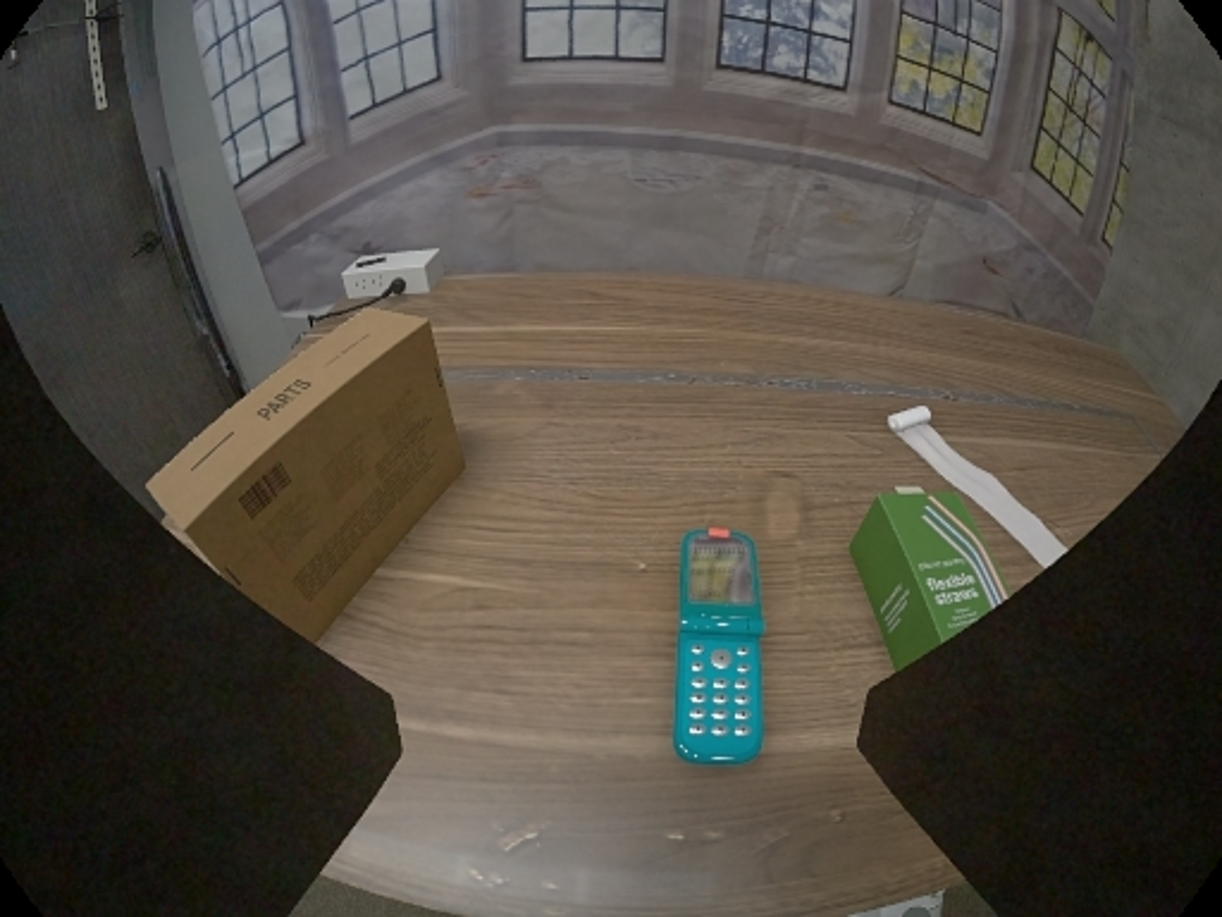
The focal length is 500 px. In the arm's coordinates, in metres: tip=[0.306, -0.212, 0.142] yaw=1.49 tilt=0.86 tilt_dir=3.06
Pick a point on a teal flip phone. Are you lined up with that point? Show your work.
Teal flip phone: at (705, 667)
Where the gripper would land if it went straight down: (618, 828)
Offset right in the image: about 0.050 m
Offset up in the image: about 0.088 m
Image right, in the arm's axes = (cos(yaw), sin(yaw)) = (cos(1.49), sin(1.49)) = (0.081, 0.997)
Image up, in the arm's axes = (-sin(yaw), cos(yaw)) = (-0.997, 0.081)
Move = offset right * image right + offset up * image up = 0.050 * (0.081, 0.997) + 0.088 * (-0.997, 0.081) = (-0.084, 0.057) m
Target = tip + move = (0.306, -0.212) + (-0.084, 0.057) = (0.222, -0.155) m
Distance to move = sqrt((-0.084)^2 + 0.057^2) = 0.102 m
Lined up (within 0.02 m)? 0.102 >= 0.02, so no
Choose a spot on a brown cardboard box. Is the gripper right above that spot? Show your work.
Brown cardboard box: at (328, 452)
Where the gripper would land if it went straight down: (618, 828)
Offset right in the image: about -0.168 m
Offset up in the image: about 0.172 m
Image right, in the arm's axes = (cos(yaw), sin(yaw)) = (cos(1.49), sin(1.49)) = (0.081, 0.997)
Image up, in the arm's axes = (-sin(yaw), cos(yaw)) = (-0.997, 0.081)
Move = offset right * image right + offset up * image up = -0.168 * (0.081, 0.997) + 0.172 * (-0.997, 0.081) = (-0.185, -0.154) m
Target = tip + move = (0.306, -0.212) + (-0.185, -0.154) = (0.121, -0.366) m
Distance to move = sqrt((-0.185)^2 + (-0.154)^2) = 0.241 m
Lined up (within 0.02 m)? 0.241 >= 0.02, so no
